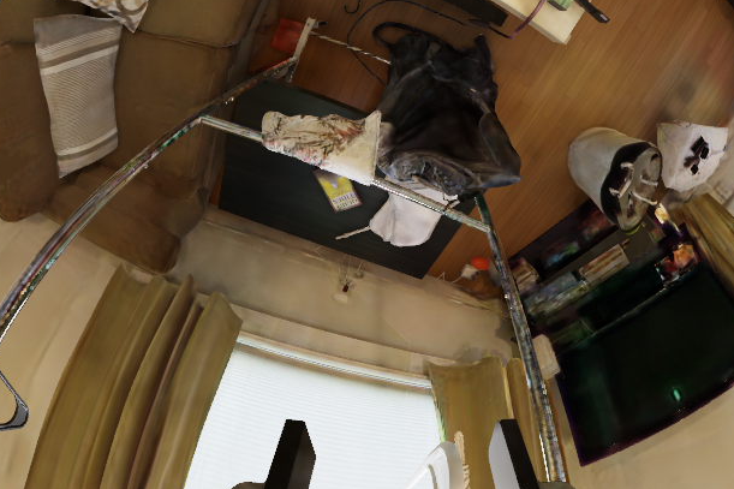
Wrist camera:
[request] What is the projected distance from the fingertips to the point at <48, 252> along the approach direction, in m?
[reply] 0.132
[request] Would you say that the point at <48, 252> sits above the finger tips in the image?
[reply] yes
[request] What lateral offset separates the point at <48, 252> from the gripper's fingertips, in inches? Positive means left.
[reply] 15.9
